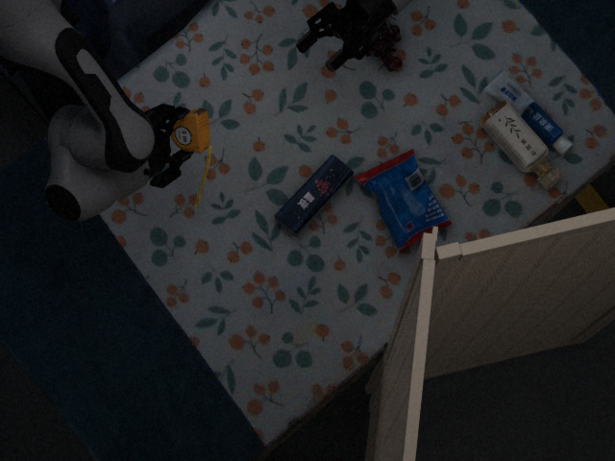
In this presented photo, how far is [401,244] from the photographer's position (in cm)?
281.4

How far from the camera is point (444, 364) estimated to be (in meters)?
3.333

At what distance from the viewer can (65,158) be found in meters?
2.397

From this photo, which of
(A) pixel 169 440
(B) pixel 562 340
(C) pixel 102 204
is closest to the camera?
(C) pixel 102 204

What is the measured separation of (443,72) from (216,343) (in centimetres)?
67.3

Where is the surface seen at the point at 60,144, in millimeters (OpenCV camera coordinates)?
(-389, -135, 2400)

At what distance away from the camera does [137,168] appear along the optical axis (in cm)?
239.3

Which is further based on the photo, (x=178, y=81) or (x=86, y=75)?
(x=178, y=81)

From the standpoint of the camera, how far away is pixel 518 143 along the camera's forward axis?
282.0 centimetres

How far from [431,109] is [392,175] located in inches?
6.27

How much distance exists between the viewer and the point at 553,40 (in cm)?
291.8

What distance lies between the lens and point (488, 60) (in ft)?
9.564

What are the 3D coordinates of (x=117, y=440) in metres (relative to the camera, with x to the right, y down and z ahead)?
(-0.345, 0.382, 2.775)

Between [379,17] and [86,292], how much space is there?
2.446 feet

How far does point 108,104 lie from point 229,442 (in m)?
0.753

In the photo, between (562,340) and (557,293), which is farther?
(562,340)

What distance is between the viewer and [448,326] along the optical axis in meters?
2.613
